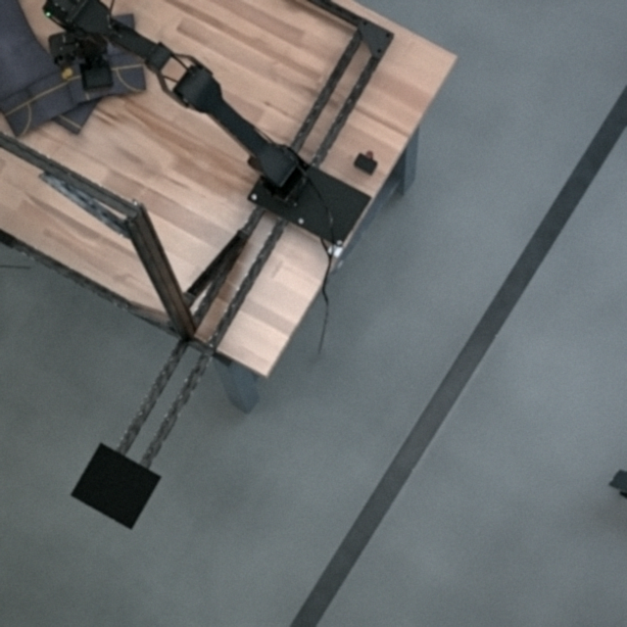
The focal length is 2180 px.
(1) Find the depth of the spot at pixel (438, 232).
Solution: 17.0 ft
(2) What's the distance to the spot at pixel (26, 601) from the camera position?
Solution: 16.5 ft
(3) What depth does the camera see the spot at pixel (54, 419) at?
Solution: 16.8 ft
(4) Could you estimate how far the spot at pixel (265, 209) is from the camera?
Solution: 14.4 ft
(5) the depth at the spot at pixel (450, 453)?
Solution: 16.6 ft
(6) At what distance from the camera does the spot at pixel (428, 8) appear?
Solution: 17.3 ft
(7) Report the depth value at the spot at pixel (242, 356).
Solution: 14.3 ft
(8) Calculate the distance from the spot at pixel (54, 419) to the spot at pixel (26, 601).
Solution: 1.4 ft
